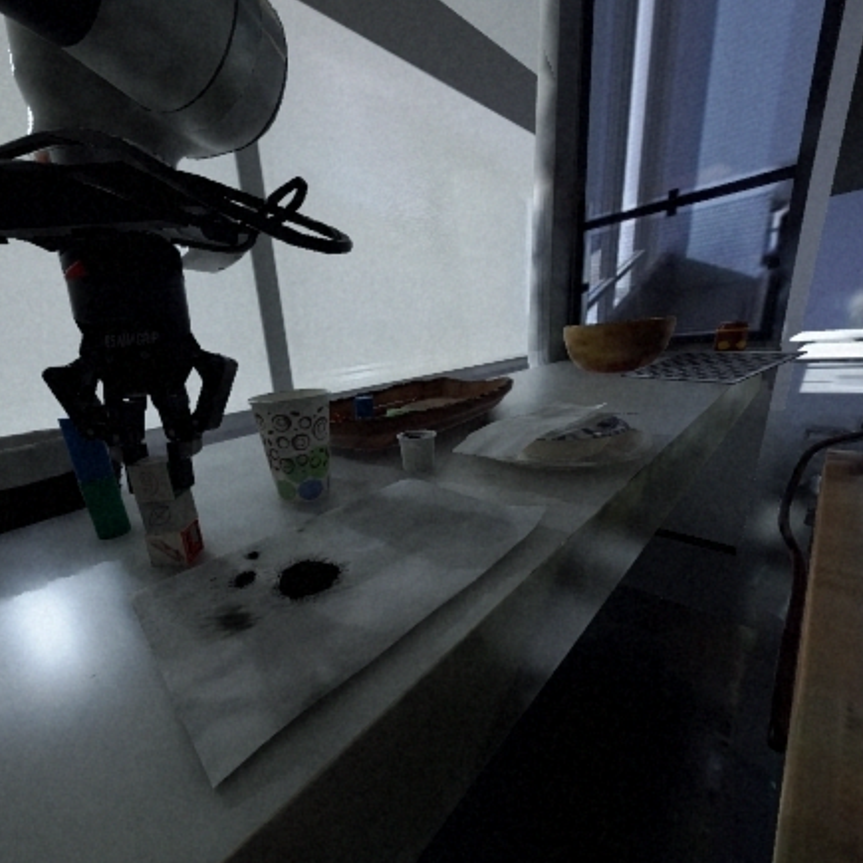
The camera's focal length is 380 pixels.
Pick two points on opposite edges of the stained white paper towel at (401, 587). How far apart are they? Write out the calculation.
Physical size ≈ 25.5 cm
Opposite edges: (170, 690), (533, 529)
Size in the image = √((533 − 170)² + (690 − 529)²) = 397 px
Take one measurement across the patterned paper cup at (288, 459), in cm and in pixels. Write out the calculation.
Physical size ≈ 13.2 cm
Opposite edges: (288, 391), (288, 503)
Size in the image = 503 − 391 = 112 px
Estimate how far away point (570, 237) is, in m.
1.600
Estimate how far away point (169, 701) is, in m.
0.190
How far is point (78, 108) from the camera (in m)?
0.231
